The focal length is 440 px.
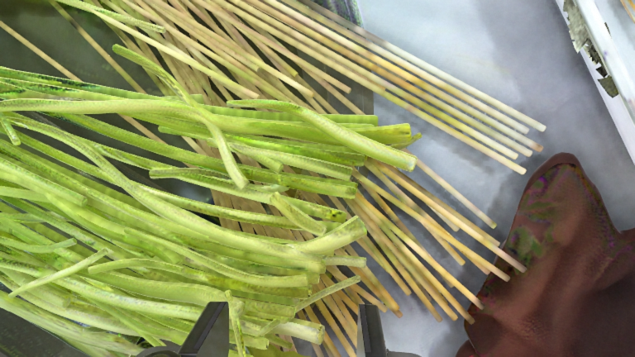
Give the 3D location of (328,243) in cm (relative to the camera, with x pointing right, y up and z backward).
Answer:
(0.5, -3.0, -20.0)

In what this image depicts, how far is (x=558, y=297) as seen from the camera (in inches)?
8.29

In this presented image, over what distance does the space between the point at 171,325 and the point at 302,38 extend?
161 millimetres

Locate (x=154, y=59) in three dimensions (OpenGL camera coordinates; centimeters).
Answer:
(-10.3, 7.6, -27.6)

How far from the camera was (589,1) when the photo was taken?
0.177 m

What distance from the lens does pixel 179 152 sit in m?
0.222

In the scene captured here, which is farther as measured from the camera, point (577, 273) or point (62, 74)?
point (62, 74)

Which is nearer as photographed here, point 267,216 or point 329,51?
point 267,216

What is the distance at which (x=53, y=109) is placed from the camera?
8.43 inches

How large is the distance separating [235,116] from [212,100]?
0.141 ft

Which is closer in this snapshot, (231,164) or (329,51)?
(231,164)

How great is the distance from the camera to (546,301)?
0.212 metres

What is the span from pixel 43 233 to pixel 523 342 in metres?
0.247

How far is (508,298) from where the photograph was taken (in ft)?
0.706

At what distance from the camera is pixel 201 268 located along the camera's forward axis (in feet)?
0.702

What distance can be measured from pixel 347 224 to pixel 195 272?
7.7 cm

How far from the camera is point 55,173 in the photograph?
0.706 feet

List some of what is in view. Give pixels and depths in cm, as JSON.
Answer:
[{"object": "skewers", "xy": [176, 39], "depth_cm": 26.8}, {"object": "thin stick", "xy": [389, 45], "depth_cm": 23.0}, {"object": "green stalk", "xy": [89, 218], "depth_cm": 20.8}]
